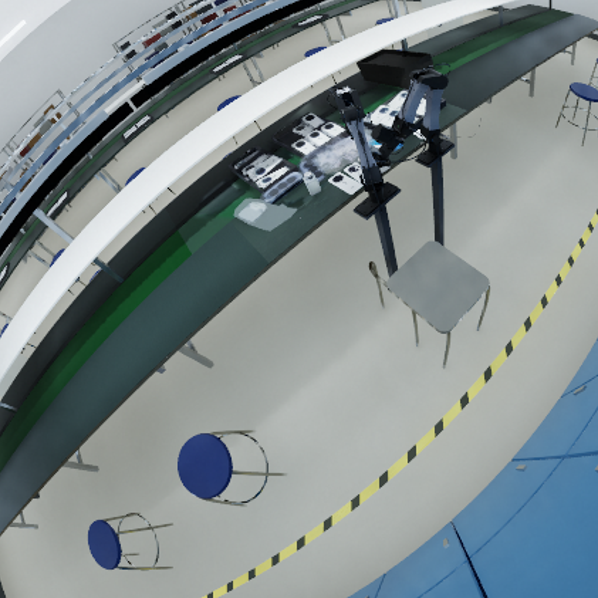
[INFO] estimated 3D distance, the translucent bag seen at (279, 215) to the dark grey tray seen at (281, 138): 71 cm.
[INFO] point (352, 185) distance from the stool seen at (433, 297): 60 cm.
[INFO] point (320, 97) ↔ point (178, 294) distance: 166 cm.
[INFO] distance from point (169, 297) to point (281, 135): 118 cm.
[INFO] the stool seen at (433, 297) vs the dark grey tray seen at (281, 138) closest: The stool.
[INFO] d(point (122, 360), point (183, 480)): 64 cm.
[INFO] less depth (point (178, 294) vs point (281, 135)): Point (178, 294).
